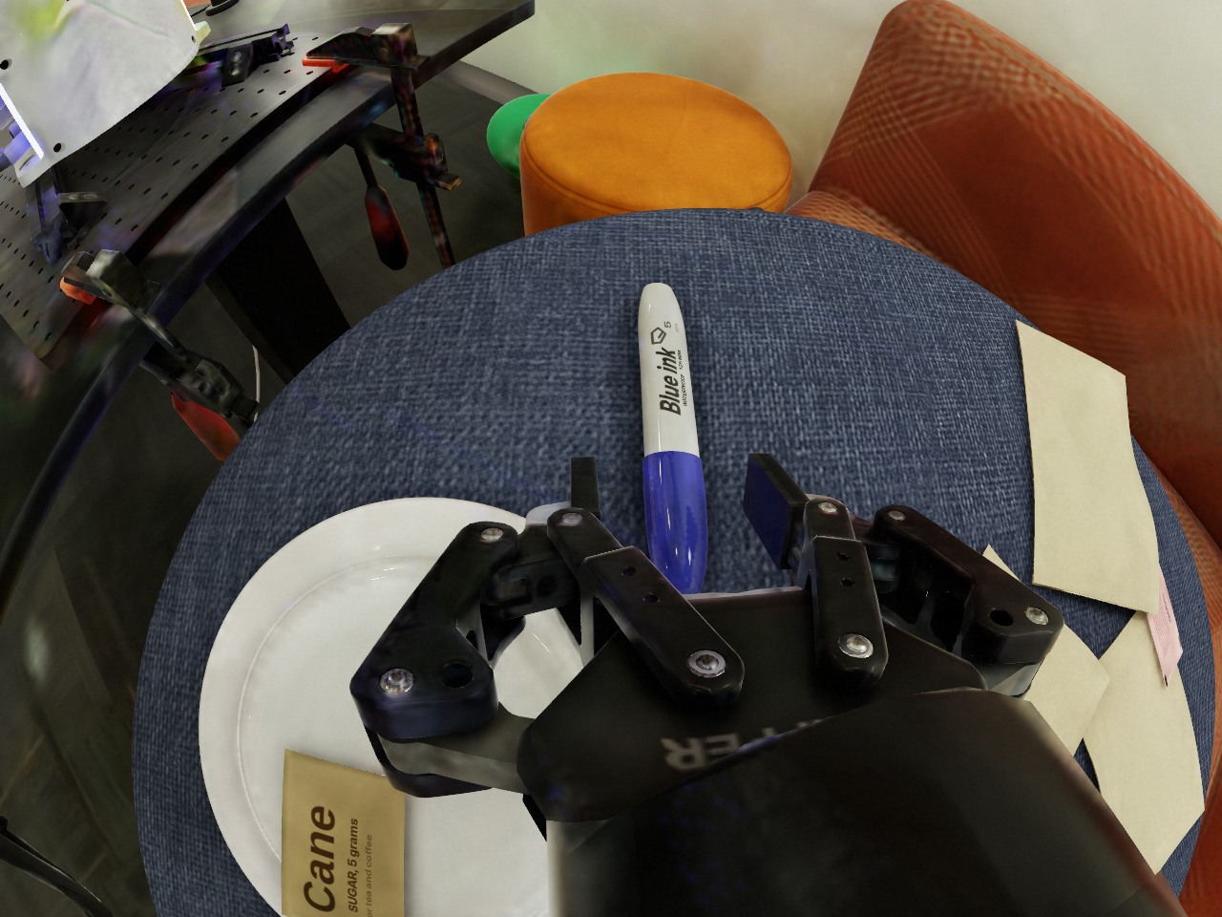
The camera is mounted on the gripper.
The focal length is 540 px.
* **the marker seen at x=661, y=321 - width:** 20 millimetres
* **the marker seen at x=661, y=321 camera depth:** 219 millimetres
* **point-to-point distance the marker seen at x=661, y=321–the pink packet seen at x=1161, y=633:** 333 millimetres
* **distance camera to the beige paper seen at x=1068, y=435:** 231 millimetres
